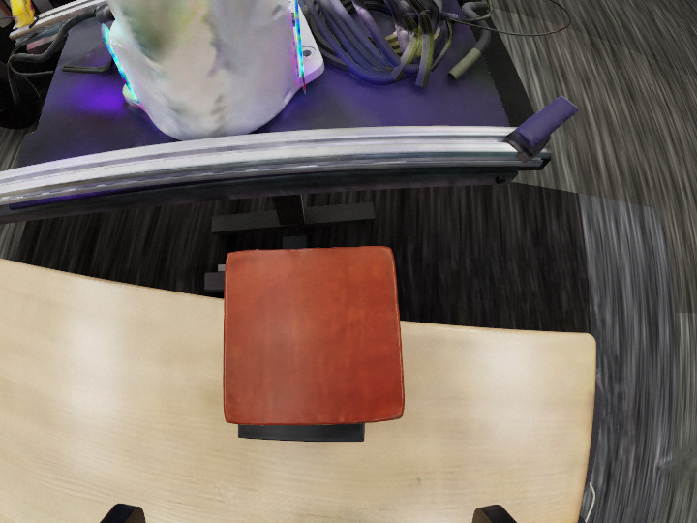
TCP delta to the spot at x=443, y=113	Right by 0.120 meters, up by 0.208 meters and forward by 0.216 meters
